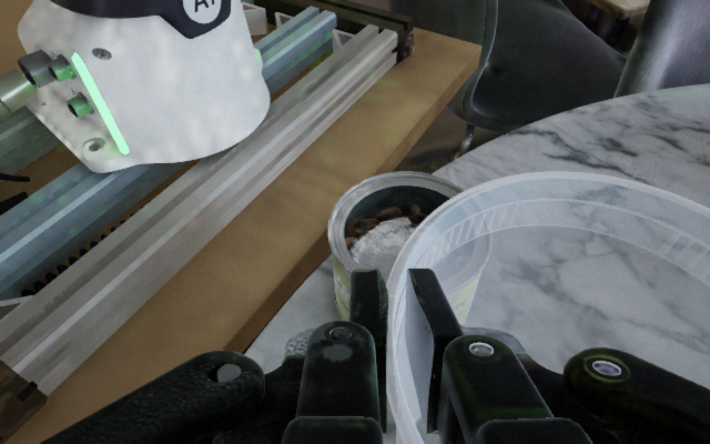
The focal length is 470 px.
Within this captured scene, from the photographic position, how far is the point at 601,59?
3.223ft

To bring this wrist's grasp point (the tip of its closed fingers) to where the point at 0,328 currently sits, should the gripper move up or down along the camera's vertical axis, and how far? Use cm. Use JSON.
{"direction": "down", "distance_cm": 4.0}

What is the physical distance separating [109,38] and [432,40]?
0.37 m

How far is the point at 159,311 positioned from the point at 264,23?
0.38 metres

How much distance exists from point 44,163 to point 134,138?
14.7 cm

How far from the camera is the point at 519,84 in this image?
966 millimetres

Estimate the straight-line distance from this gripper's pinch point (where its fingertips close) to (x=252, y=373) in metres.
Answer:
0.06

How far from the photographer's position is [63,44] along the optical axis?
30.6cm

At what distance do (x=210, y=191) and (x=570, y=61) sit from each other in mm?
905

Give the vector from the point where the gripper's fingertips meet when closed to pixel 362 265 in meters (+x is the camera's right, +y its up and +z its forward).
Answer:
(-0.006, -0.002, 0.122)

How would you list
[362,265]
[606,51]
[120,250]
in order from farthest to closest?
[606,51], [120,250], [362,265]

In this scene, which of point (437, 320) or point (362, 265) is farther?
point (362, 265)

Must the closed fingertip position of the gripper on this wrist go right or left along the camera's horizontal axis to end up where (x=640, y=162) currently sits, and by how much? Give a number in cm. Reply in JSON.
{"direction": "right", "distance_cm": 21.3}

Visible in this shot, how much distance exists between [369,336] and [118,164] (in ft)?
1.07

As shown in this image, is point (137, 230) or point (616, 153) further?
point (616, 153)

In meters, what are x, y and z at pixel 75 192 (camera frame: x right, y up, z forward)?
(-0.202, 0.021, 0.344)

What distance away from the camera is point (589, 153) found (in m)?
0.38

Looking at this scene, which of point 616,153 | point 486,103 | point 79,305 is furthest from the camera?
point 486,103

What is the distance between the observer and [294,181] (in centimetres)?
40.4

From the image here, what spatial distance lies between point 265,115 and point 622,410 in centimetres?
37.3

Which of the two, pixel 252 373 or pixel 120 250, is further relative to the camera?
pixel 120 250

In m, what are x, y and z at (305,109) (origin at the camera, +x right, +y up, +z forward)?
(-0.043, 0.097, 0.408)

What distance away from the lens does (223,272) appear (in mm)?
343

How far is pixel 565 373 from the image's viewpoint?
2.96 inches

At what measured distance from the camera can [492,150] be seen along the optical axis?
38.2 centimetres

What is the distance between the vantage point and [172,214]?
0.33 metres

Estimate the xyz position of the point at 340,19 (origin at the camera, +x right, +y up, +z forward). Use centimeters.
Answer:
(-1.7, 22.4, 52.5)
